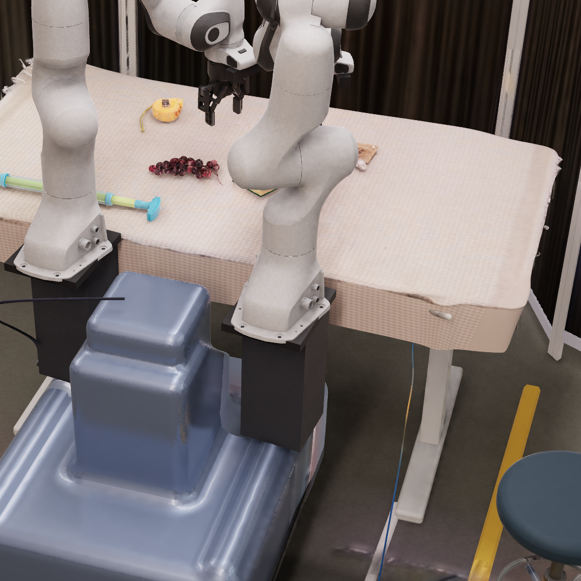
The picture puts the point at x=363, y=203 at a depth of 10.5 feet.
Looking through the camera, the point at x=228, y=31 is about 10.0 feet away.
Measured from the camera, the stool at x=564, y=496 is 9.3 feet away.
